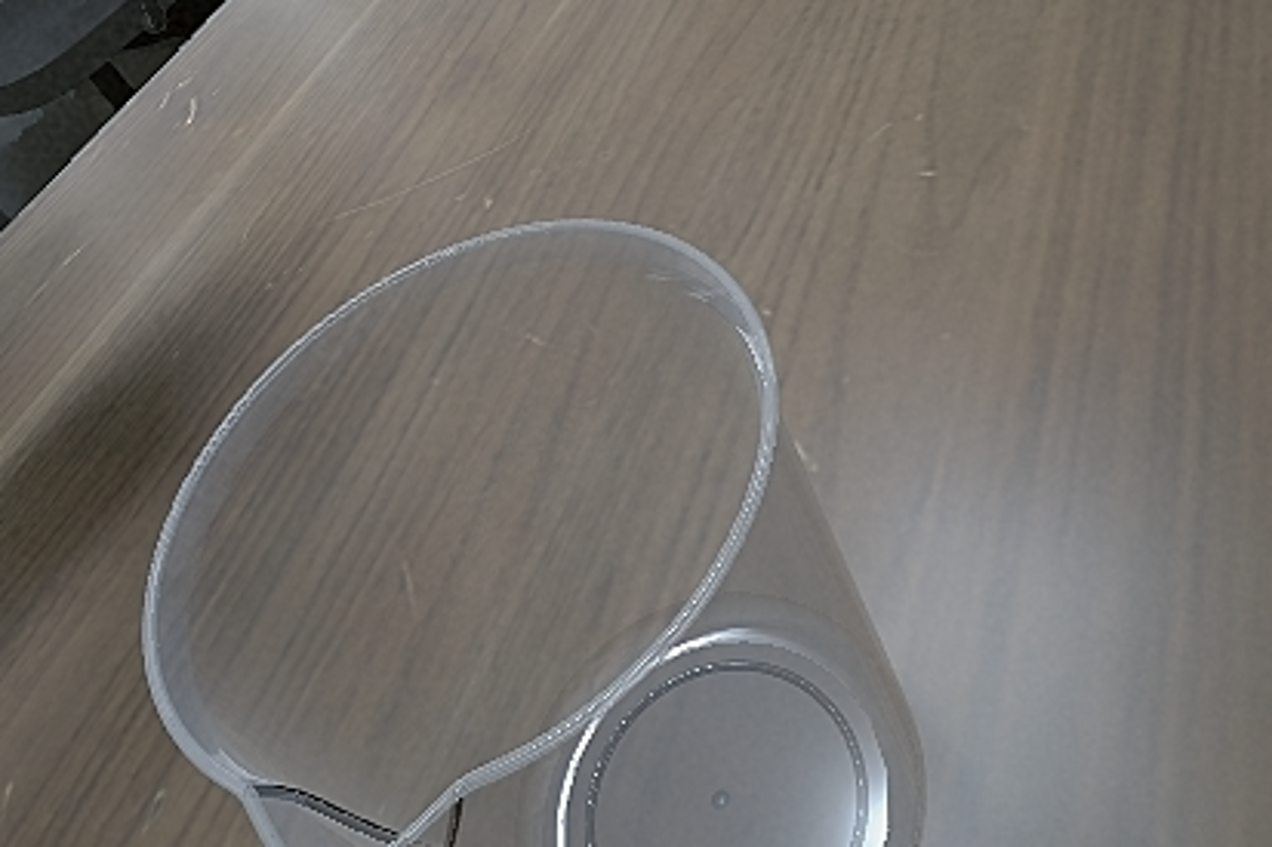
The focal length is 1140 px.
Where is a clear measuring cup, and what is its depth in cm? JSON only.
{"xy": [482, 660], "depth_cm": 18.4}
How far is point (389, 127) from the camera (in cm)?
39.0
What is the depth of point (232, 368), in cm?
32.5
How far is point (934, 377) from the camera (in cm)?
22.8
